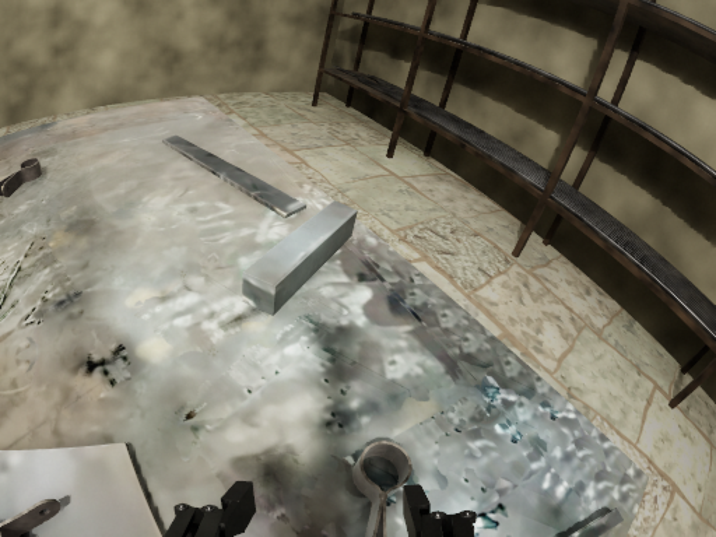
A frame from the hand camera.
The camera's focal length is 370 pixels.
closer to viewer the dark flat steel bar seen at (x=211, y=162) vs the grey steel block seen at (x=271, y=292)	grey steel block
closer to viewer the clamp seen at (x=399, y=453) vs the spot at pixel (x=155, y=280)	clamp seen at (x=399, y=453)
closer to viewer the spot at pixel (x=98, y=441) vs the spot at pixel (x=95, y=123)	spot at pixel (x=98, y=441)
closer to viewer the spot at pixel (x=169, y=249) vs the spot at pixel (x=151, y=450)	spot at pixel (x=151, y=450)
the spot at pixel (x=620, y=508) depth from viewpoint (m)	0.234
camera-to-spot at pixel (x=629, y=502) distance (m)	0.238
